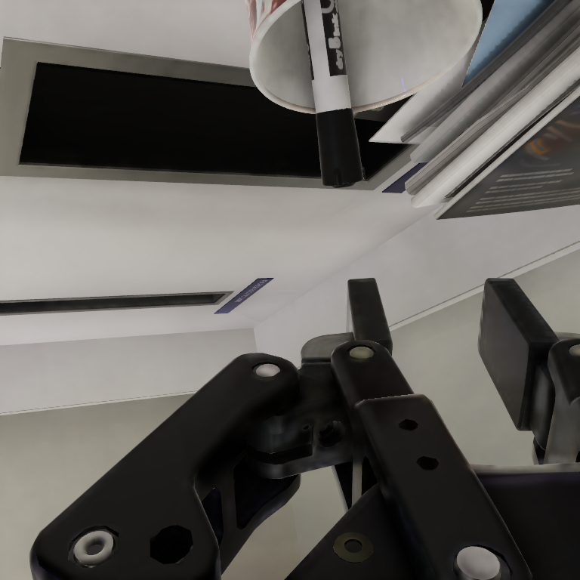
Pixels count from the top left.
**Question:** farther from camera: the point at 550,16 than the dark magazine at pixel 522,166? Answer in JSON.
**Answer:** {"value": false}

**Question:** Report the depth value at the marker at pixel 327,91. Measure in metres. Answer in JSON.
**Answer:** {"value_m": 0.284}

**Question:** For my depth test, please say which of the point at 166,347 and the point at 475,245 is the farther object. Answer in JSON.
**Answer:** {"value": "point at 166,347"}

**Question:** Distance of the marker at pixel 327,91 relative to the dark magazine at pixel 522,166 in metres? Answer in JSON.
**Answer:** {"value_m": 0.131}

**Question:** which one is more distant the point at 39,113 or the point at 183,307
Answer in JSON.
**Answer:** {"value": "point at 183,307"}

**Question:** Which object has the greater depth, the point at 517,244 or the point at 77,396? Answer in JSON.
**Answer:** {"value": "point at 77,396"}

